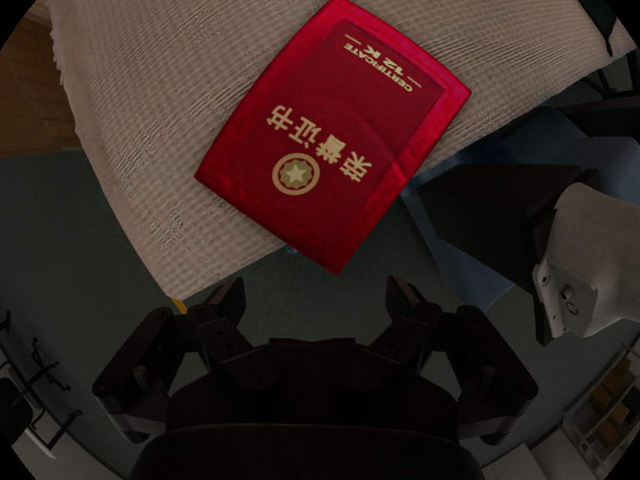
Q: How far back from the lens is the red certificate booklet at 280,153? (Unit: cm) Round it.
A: The camera is 20 centimeters from the red certificate booklet at 280,153.
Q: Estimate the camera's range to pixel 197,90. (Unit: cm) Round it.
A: The depth is 20 centimeters.
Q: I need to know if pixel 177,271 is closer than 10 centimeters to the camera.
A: No
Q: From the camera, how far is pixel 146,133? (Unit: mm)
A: Around 204 millimeters.
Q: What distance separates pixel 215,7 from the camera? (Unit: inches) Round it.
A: Around 7 inches.
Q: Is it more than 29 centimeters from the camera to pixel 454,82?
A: No
